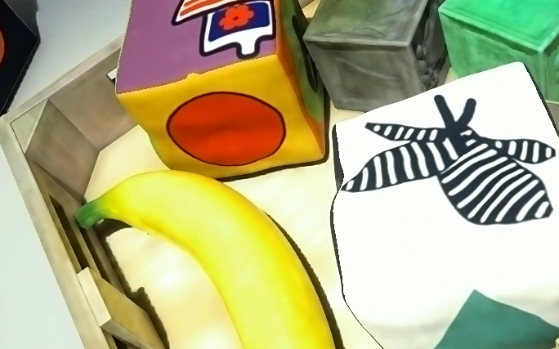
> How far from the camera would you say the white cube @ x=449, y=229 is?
207 millimetres.
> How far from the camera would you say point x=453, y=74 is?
346 millimetres.
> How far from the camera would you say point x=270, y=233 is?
296 millimetres.
